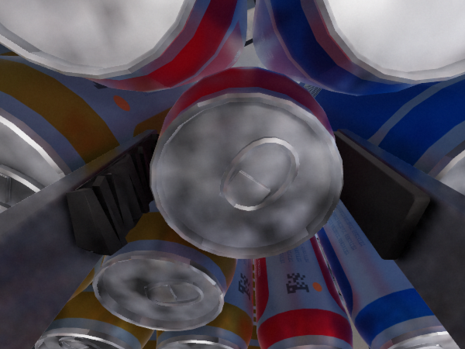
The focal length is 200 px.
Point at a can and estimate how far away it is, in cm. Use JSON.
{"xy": [282, 161], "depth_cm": 5.6}
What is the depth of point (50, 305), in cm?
3.8
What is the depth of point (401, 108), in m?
0.066
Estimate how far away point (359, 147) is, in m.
0.064
